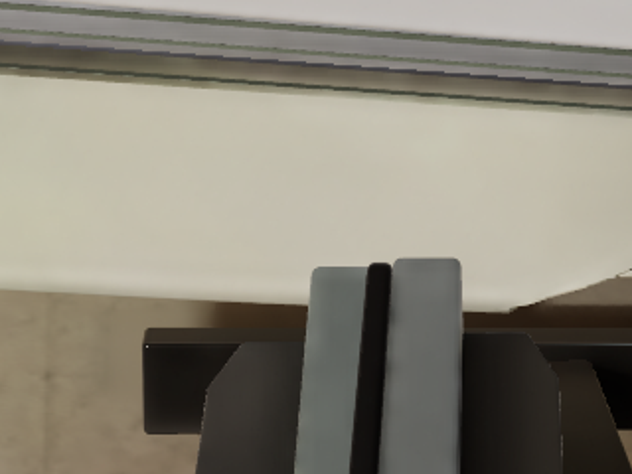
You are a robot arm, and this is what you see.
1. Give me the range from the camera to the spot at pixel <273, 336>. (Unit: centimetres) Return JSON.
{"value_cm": 109.7}
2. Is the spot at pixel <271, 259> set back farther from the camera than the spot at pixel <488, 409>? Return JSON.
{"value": true}
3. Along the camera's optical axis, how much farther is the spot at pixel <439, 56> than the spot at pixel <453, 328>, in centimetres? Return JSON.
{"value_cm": 14.0}
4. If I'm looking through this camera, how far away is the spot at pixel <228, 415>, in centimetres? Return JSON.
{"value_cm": 10.2}
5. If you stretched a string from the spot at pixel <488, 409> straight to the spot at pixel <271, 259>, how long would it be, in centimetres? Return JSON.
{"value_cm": 14.6}
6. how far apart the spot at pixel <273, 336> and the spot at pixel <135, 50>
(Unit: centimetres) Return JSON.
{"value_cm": 86.4}
